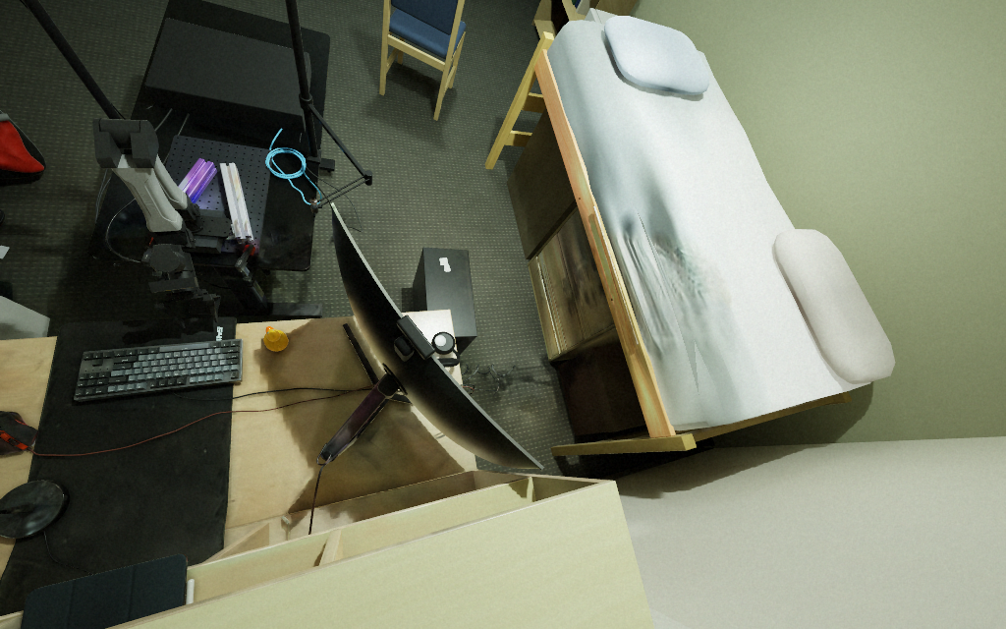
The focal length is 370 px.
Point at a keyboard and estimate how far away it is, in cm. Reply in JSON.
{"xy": [136, 366], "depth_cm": 99.9}
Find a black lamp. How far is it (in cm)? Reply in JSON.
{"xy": [20, 520], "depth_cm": 83.6}
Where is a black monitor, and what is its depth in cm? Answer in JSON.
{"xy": [490, 444], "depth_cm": 77.0}
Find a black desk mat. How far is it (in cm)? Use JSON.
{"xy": [153, 478], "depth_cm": 95.3}
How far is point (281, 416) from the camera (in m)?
1.10
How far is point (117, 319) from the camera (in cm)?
166.7
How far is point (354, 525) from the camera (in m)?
0.66
